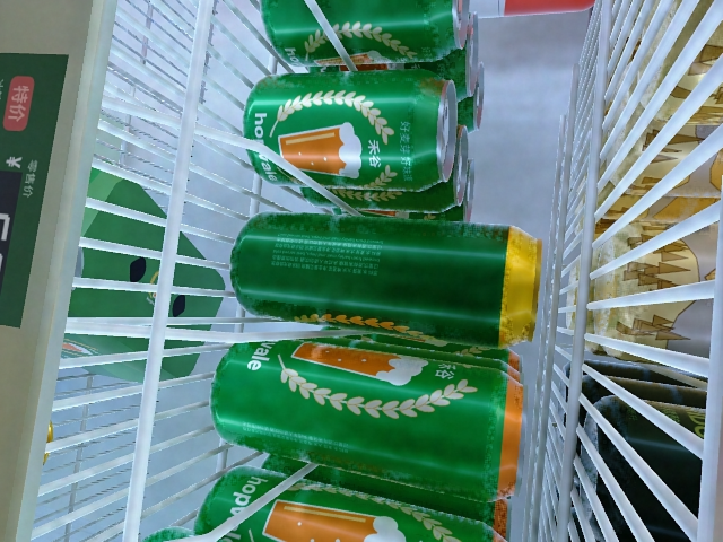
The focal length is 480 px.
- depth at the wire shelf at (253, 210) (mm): 306
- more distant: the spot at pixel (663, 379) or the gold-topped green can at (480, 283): spot at pixel (663, 379)
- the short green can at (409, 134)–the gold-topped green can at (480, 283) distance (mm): 82
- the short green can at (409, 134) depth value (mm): 241
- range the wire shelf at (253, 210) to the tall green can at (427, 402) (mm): 161
